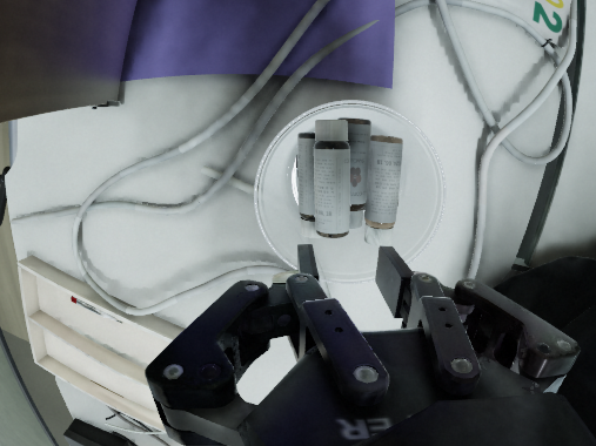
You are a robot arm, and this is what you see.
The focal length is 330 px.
Before approaching the grey cable located at 500,12, the arm must first move 0.142 metres to the right and 0.183 metres up.
Before approaching the small bottle located at 330,167, the arm must first move 0.002 metres to the left and 0.043 metres up.
Before approaching the spot at pixel 576,170, the arm must first move 0.245 metres to the right and 0.058 metres up.
Before approaching the spot at pixel 186,6, the arm must first move 0.113 metres to the left and 0.181 metres up.
Before approaching the spot at pixel 96,44, the arm must first move 0.155 metres to the left and 0.139 metres up.
Along the tool axis, the grey cable located at 500,12 sits beyond the tool tip by 0.082 metres.
Ignoring sideways offset, the small bottle located at 330,167 is ahead of the fingertips along the gripper's axis by 0.045 metres.
Counting only the direction the gripper points, the spot at pixel 576,170 is ahead of the jaw tips by 0.077 metres.
